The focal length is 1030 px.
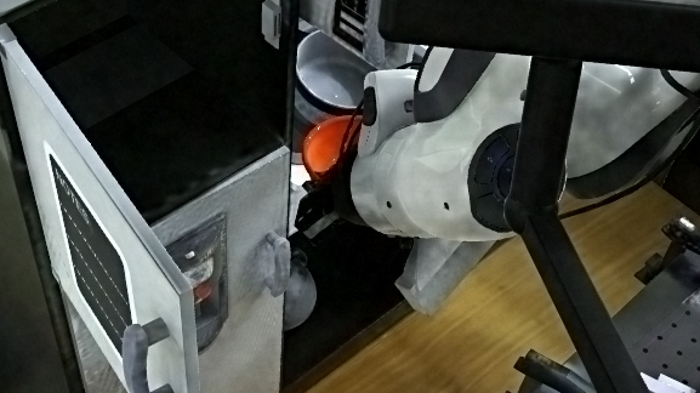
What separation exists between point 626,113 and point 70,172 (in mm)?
384

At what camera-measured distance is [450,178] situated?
68.1 centimetres

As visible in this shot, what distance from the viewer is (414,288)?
2.743 feet

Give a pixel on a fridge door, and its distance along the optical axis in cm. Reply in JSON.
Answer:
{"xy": [148, 318], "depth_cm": 66.8}

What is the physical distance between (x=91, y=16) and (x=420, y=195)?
59.1 cm

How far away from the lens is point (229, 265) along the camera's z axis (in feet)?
3.703

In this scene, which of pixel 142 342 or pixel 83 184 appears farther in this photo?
pixel 83 184

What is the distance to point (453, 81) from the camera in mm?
714

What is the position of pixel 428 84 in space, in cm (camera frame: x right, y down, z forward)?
(5.4, -7.7, 73.6)

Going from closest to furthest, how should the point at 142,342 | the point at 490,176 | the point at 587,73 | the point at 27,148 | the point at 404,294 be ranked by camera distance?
the point at 142,342 < the point at 490,176 < the point at 587,73 < the point at 27,148 < the point at 404,294

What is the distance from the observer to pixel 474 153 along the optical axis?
67.0cm

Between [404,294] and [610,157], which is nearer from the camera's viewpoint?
[610,157]

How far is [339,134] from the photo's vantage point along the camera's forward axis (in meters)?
1.047

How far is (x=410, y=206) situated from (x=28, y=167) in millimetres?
314

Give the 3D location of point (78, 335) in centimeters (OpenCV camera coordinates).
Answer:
(-27.3, 13.9, 101.4)

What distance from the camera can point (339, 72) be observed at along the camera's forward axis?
1335 mm

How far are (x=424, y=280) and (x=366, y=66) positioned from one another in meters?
0.545

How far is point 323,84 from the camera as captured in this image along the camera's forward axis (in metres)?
1.318
